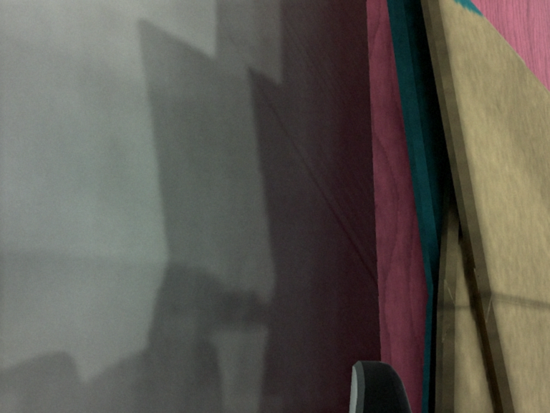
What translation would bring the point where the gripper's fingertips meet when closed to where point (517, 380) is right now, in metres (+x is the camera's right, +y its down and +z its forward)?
(0.012, 0.005, 0.030)

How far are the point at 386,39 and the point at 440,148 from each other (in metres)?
0.045

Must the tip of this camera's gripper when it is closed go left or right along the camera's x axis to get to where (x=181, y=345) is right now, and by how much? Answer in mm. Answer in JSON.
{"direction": "left", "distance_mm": 70}

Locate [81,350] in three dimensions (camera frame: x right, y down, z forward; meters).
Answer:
(-0.047, 0.035, 0.157)

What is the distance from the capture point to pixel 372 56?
0.184 metres

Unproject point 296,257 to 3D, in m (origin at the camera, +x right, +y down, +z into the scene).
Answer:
(0.008, 0.018, 0.234)

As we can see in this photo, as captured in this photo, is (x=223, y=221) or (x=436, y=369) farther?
(x=223, y=221)

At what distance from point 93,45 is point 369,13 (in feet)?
0.259

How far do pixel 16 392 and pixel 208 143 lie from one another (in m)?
0.095

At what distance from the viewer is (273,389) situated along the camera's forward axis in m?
0.213

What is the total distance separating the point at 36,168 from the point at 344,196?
0.470ft

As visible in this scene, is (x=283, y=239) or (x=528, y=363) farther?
(x=283, y=239)

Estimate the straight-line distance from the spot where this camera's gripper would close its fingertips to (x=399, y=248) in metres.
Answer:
0.057

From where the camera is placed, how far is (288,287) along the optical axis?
0.228 metres

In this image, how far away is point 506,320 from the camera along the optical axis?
148 mm

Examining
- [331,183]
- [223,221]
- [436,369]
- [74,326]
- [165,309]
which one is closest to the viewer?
[436,369]

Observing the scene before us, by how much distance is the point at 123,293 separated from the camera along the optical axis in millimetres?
169

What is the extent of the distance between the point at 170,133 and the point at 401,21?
0.077 meters

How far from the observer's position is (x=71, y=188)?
0.161 meters

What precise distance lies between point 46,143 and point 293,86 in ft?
0.380

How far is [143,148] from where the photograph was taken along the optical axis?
0.182m

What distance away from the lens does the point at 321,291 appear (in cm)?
24.4

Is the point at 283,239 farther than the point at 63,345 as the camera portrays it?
Yes

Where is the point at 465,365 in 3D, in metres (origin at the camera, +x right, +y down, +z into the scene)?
(0.040, 0.034, 0.136)

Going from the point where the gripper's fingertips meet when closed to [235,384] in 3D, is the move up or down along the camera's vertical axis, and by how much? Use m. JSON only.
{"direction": "down", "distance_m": 0.020}

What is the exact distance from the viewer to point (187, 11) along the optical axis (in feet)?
0.674

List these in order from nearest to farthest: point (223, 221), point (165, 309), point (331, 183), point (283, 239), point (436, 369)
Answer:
point (436, 369) → point (165, 309) → point (223, 221) → point (283, 239) → point (331, 183)
